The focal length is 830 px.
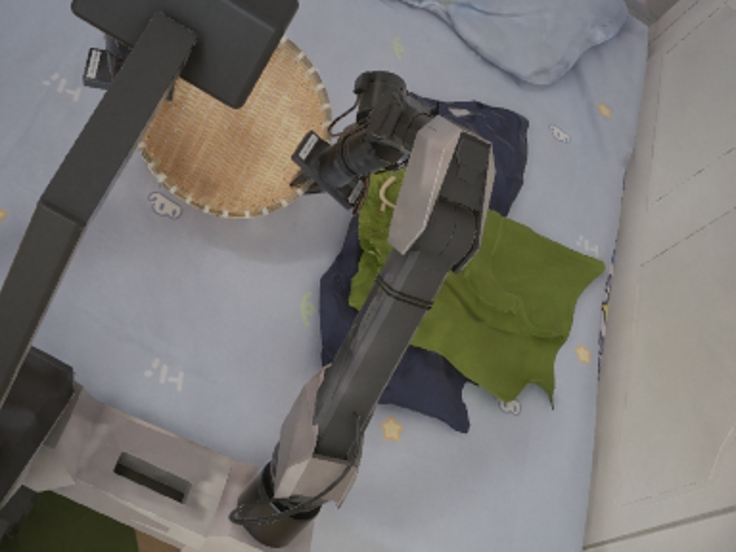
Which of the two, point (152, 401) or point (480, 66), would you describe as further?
point (480, 66)

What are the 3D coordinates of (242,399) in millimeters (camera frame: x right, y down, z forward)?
(-168, 165, 1113)

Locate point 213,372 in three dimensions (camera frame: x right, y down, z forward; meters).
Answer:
(-0.206, 0.129, 1.111)

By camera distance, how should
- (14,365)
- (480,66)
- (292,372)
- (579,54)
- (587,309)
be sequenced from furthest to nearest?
1. (579,54)
2. (480,66)
3. (587,309)
4. (292,372)
5. (14,365)

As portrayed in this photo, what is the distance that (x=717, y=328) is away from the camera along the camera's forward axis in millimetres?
1274

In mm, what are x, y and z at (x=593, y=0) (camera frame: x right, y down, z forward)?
(523, -639, 1951)

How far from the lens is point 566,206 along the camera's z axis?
1606mm

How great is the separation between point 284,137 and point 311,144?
13.0 centimetres

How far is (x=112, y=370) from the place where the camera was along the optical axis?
3.427 ft

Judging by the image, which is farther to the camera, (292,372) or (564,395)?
(564,395)

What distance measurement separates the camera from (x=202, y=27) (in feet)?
2.102

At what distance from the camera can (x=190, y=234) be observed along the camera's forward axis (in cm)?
119.0

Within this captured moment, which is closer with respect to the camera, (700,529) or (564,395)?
(700,529)

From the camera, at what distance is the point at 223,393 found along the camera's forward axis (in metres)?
1.104

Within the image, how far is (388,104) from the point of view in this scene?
0.954m

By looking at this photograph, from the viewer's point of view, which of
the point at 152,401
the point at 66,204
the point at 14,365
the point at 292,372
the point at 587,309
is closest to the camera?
the point at 66,204

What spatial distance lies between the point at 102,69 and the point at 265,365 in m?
0.441

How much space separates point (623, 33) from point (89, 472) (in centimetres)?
159.8

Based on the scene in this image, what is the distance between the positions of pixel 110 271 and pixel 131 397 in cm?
17.9

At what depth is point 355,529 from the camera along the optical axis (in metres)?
1.126

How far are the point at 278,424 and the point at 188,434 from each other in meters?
0.125

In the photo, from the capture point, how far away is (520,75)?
1710 millimetres

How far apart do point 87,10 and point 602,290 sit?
1.135 metres
